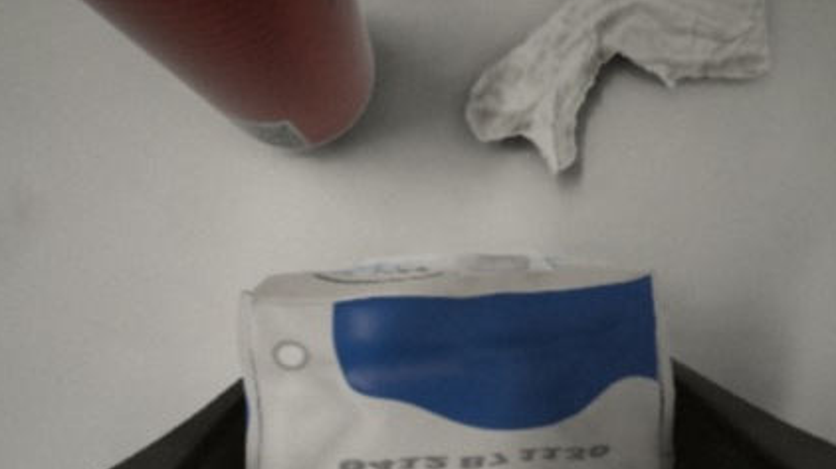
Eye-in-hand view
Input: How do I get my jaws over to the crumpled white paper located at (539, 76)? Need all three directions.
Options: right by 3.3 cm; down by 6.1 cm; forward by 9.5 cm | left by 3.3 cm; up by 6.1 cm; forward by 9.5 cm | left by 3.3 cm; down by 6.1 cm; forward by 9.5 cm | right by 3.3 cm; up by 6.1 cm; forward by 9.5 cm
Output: right by 3.3 cm; up by 6.1 cm; forward by 9.5 cm
